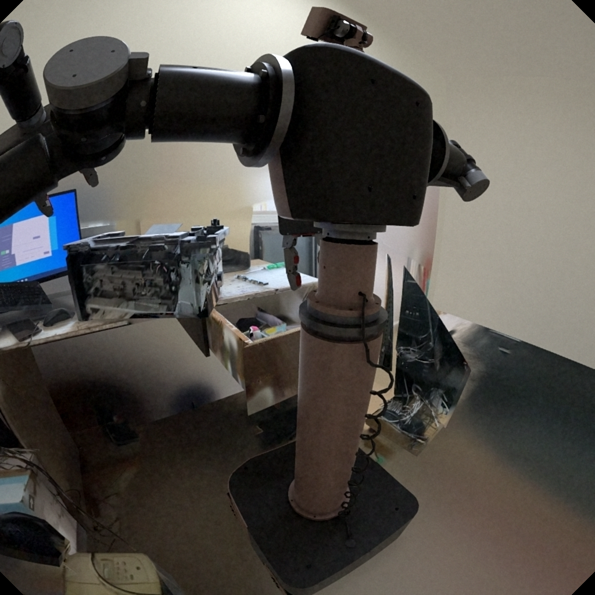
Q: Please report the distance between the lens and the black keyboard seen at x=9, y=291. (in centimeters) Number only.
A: 50.0
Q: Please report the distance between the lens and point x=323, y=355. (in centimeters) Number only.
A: 46.4
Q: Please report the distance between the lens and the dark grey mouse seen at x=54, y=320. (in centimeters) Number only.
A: 53.6
